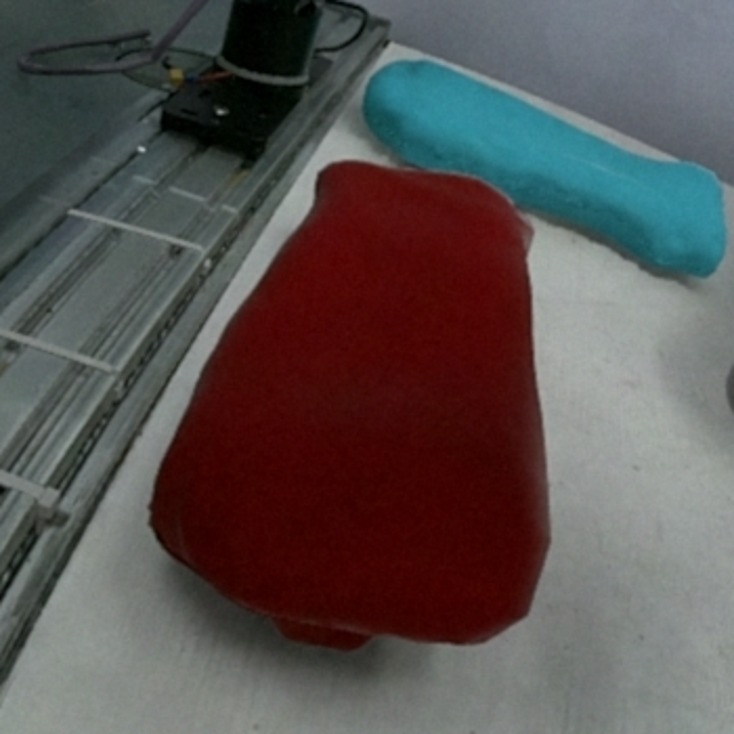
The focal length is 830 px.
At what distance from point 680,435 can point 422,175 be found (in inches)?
7.08

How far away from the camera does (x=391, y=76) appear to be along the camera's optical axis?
534 millimetres

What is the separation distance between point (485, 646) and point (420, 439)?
0.094 meters

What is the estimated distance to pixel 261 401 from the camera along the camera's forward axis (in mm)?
222

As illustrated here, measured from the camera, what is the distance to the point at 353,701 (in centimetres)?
23.0

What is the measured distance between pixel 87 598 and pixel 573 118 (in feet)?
2.210

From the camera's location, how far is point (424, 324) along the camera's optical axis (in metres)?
0.271

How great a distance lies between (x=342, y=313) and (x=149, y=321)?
108 mm

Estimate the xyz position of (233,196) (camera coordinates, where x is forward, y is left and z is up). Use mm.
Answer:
(444, 72, 95)

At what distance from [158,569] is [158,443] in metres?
0.055

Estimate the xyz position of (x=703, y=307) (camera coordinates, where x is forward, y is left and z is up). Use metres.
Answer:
(0.522, -0.224, 0.044)

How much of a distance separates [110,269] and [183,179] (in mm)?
102

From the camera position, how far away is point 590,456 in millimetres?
357

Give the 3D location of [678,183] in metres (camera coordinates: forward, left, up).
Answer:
(0.533, -0.212, 0.130)

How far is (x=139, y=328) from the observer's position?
33.6 centimetres

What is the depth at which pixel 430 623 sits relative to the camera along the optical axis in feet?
0.612

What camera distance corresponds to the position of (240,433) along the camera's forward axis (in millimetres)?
209

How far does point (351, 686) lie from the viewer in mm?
234
